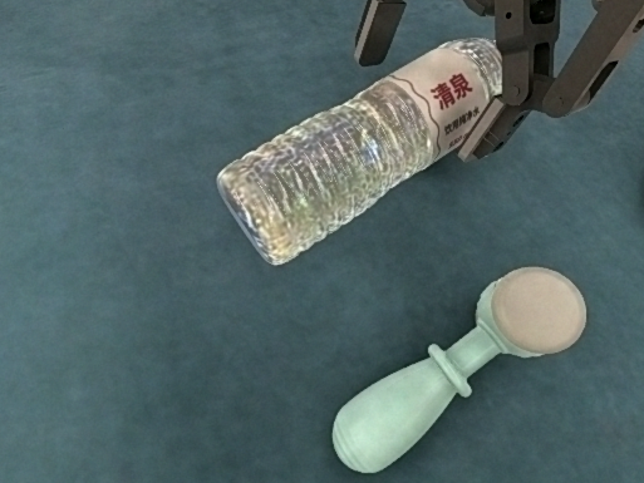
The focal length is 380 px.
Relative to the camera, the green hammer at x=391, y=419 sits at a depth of 167 mm.
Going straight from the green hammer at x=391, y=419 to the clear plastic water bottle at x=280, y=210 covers 109 mm.
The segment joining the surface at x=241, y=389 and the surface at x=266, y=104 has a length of 201 mm.
